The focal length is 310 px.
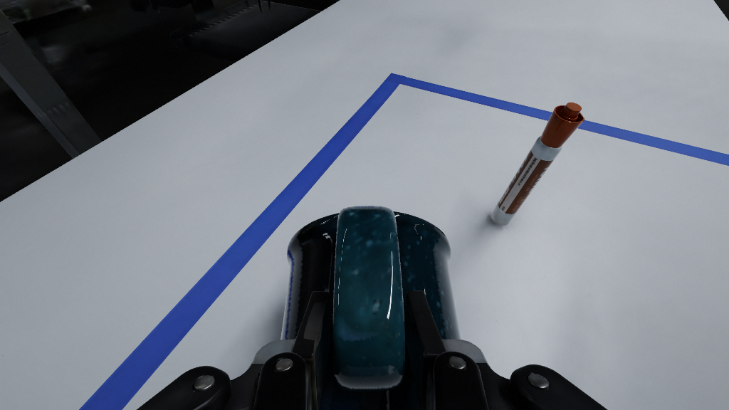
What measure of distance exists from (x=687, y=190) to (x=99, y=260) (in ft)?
1.828

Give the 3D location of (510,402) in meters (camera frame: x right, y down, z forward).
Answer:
(0.036, 0.049, 0.077)

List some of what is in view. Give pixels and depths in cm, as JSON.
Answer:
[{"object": "marker", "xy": [512, 203], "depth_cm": 26.1}]

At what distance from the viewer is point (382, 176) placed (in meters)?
0.328

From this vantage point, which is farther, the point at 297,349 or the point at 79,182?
the point at 79,182

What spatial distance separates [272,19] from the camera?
1245 millimetres

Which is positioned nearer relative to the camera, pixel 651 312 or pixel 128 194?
pixel 651 312

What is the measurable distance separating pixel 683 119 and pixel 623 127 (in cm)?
8.6

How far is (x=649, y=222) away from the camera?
11.38 inches

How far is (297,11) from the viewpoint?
4.296 feet

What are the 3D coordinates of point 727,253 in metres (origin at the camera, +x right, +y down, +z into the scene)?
(0.313, 0.041, 0.267)

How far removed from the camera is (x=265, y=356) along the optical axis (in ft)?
0.305

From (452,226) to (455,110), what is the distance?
19.5 centimetres

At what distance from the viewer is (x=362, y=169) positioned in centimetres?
33.5

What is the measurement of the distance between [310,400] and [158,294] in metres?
0.209

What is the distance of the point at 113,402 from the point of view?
0.639ft

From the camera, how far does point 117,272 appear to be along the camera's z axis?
9.99 inches

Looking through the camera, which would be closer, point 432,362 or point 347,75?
point 432,362
